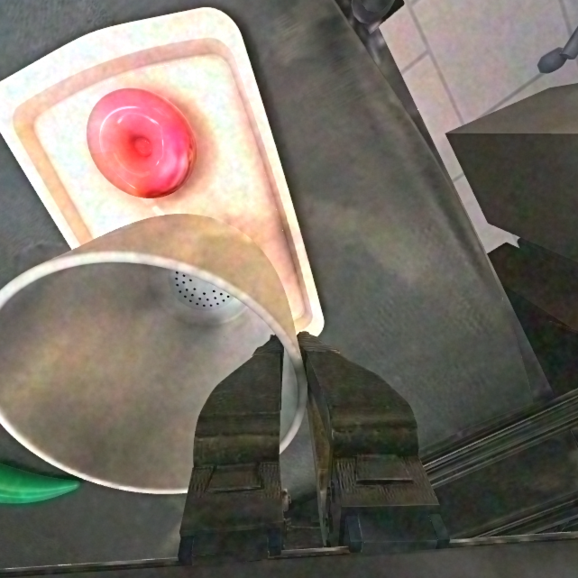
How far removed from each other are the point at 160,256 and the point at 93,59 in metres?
0.147

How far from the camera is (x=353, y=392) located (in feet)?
0.282

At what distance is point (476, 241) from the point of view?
22.9 cm

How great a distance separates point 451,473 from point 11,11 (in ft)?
1.618

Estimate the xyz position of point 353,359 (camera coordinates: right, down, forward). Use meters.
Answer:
(0.057, 0.061, 0.276)

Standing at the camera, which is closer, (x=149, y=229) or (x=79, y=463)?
(x=149, y=229)

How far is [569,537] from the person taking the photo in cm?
6.4

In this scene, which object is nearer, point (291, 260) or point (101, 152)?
point (101, 152)

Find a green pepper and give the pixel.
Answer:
(0,487)

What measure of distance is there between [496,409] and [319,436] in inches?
11.16

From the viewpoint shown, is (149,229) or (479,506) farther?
(479,506)

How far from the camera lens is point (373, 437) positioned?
0.245ft

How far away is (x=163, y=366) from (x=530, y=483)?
0.431 metres

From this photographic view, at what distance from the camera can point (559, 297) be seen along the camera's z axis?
784 mm

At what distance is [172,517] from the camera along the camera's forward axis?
1.231ft

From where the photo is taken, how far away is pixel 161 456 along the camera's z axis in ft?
0.537

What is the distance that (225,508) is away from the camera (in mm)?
64

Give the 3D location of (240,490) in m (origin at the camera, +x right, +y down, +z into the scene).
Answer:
(-0.010, 0.042, 0.067)
